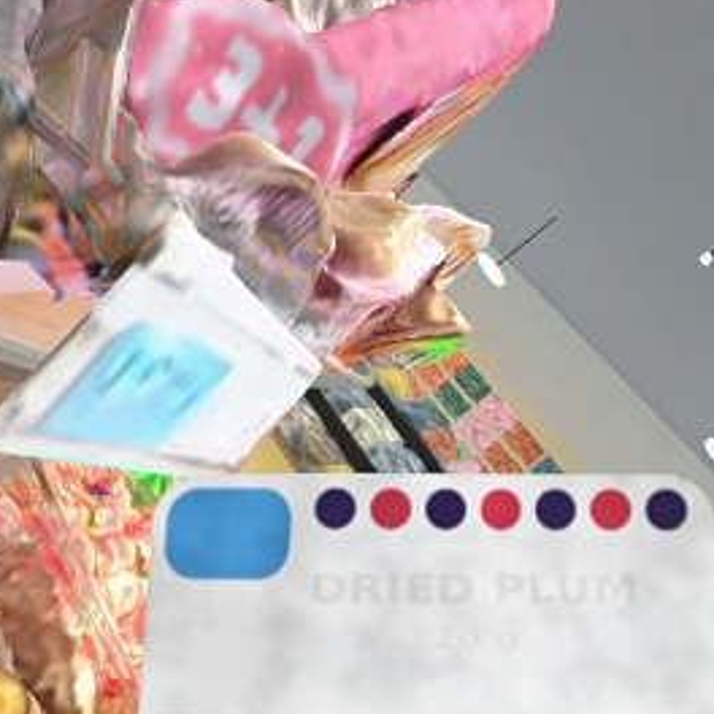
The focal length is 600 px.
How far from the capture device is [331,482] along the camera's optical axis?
0.280 ft

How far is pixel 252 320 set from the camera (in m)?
0.14

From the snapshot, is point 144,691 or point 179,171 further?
point 179,171

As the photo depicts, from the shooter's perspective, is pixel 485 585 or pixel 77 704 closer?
pixel 485 585

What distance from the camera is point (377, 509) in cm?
8.3

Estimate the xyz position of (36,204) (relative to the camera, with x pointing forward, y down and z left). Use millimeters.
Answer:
(118, -23, 51)

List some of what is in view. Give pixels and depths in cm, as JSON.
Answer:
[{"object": "price tag", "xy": [117, 404], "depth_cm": 12.9}]

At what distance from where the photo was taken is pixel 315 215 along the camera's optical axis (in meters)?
0.13

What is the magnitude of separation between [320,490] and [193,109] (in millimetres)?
96

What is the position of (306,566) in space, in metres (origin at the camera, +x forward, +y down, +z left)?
(0.082, 0.030, 0.006)

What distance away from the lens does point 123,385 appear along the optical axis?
0.13 metres

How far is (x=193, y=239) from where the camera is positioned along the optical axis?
0.12 metres

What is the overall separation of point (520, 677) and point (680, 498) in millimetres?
33

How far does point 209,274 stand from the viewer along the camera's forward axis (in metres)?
0.12

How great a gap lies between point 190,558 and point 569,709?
0.185 ft

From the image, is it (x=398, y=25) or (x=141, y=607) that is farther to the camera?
(x=141, y=607)

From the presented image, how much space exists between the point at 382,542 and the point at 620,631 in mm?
35

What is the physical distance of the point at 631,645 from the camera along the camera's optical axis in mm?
71
